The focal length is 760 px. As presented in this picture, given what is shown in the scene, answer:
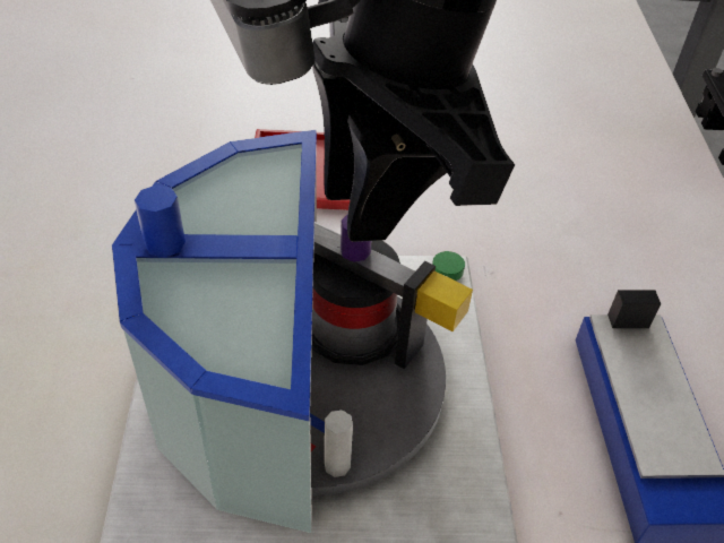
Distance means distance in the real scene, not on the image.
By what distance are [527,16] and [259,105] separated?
0.330m

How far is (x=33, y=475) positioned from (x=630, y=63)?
650mm

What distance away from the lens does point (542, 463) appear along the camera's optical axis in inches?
17.40

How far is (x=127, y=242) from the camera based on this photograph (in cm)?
37.0

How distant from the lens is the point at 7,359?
1.569 ft

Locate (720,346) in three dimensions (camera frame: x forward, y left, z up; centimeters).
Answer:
(50.9, -24.0, -5.0)

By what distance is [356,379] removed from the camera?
0.438 m

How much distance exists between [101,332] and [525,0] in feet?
1.980

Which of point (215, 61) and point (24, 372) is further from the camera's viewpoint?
point (215, 61)

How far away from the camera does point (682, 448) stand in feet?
1.375

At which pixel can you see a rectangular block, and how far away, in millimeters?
(658, 503), 399 millimeters

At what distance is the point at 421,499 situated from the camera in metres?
0.399

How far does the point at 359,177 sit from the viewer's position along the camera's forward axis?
1.125 feet

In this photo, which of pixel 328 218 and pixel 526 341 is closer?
pixel 526 341

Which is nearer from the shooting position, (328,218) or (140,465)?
(140,465)

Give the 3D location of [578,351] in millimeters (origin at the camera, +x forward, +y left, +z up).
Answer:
(499, -142, -52)

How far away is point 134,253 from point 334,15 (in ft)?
0.532

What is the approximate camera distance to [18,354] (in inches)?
18.93
